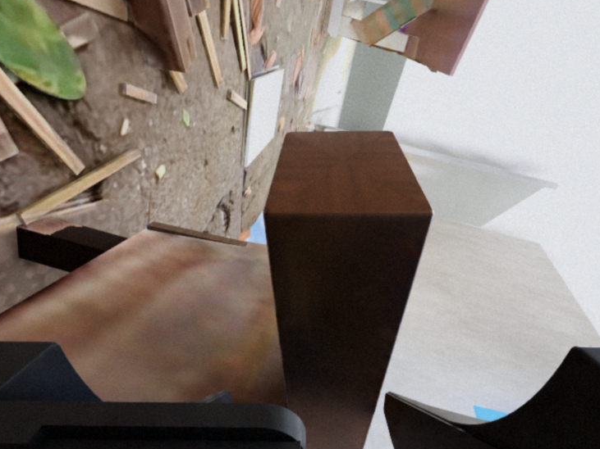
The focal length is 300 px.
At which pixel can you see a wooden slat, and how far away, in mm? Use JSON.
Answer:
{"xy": [55, 141], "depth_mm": 327}

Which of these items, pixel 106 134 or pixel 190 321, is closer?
pixel 190 321

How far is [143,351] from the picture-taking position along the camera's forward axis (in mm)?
190

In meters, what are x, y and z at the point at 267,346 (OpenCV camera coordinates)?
(-0.023, 0.086, 0.211)

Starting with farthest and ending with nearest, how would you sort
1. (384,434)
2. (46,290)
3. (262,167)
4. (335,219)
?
(384,434) > (262,167) > (46,290) > (335,219)

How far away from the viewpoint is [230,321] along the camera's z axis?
0.751ft

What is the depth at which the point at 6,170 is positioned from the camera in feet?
0.999

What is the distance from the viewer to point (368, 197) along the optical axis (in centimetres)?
7.3

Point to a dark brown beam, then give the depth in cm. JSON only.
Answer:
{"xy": [347, 197], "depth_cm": 7.3}

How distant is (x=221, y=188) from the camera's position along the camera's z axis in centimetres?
88.1

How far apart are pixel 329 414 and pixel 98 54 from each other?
443 millimetres

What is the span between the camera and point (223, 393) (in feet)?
0.436

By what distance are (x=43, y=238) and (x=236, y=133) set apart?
63.6 cm

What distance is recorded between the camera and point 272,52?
3.491 ft

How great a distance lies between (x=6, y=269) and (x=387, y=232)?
0.435 m

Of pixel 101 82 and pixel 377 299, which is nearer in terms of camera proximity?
pixel 377 299

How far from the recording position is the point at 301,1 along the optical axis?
125.3cm

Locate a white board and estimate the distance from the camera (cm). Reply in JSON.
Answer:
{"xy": [270, 90], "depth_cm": 104.5}

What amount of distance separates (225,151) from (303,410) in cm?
78.8

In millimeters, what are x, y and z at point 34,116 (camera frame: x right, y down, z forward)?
(-263, -107, 302)
